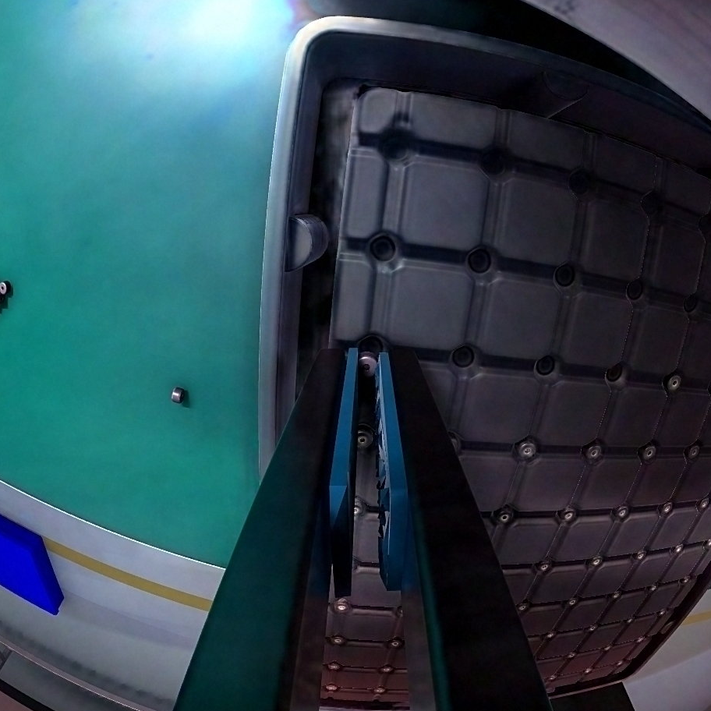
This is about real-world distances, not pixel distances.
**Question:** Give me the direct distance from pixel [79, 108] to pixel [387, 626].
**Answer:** Approximately 228 mm.

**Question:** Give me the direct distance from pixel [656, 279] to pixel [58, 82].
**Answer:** Approximately 216 mm.

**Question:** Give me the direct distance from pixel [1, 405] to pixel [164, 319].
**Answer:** Approximately 115 mm.

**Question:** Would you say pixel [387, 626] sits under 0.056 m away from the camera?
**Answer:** nope

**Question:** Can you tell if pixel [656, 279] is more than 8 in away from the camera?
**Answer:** nope

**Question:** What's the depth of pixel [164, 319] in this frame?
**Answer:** I'd say 136 mm.

